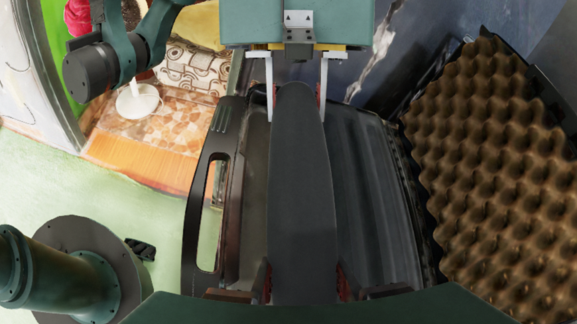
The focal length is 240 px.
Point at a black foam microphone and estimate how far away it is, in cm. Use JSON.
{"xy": [314, 215], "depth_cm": 15.8}
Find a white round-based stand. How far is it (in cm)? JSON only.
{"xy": [129, 104], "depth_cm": 115.6}
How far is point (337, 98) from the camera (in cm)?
54.6
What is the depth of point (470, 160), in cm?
26.0
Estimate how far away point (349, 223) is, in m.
0.270
